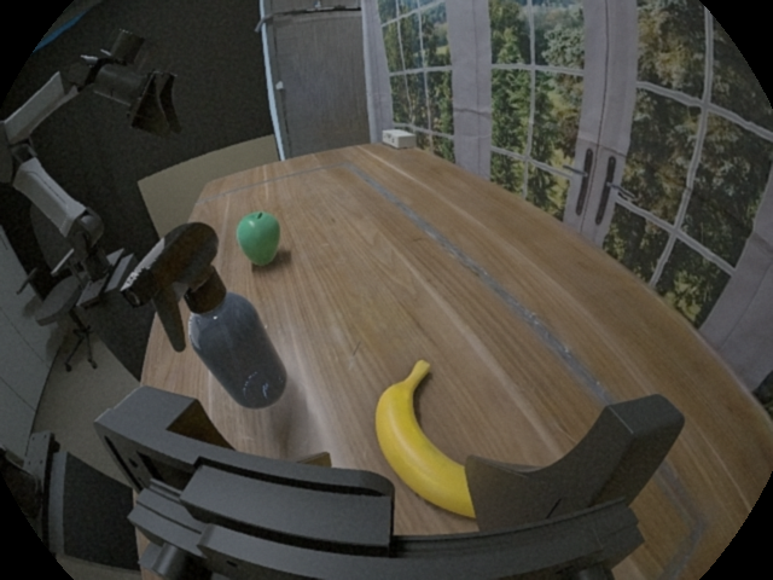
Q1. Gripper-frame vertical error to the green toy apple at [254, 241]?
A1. up: 0.082 m

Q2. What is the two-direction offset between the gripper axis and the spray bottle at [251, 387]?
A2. left: 0.120 m, down: 0.011 m

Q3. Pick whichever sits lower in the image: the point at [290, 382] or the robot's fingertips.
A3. the robot's fingertips

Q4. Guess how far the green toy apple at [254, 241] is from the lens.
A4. 0.383 m

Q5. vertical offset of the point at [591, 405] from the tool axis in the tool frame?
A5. down: 0.047 m

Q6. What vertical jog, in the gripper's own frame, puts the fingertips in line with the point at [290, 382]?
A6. down: 0.040 m

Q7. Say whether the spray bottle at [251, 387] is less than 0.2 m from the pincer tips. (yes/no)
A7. yes

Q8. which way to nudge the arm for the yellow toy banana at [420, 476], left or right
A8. right

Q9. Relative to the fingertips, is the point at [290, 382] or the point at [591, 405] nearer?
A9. the point at [290, 382]

